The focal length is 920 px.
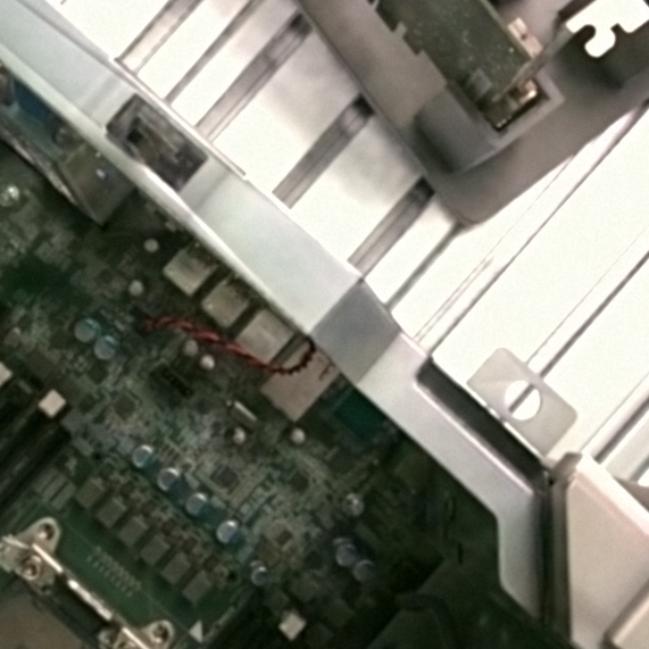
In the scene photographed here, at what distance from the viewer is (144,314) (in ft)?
1.064

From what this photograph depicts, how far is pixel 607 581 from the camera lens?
0.657 feet

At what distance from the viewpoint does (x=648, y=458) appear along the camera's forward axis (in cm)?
38.3

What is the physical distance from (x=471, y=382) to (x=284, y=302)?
0.048 metres

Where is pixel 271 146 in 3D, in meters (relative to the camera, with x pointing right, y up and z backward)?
(-0.022, 0.070, -0.365)

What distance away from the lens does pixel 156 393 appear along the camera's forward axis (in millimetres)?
331

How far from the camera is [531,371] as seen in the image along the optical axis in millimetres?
211

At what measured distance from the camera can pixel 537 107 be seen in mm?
333

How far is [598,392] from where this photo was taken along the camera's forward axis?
0.381 metres

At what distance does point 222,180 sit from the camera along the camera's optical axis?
0.188m

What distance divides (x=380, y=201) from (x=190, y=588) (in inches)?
6.52

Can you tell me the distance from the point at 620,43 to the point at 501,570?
0.227 m

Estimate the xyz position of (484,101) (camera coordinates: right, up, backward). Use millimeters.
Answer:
(53, 75, -325)

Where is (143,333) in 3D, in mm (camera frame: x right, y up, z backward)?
(-66, -3, -329)

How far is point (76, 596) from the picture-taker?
1.055ft
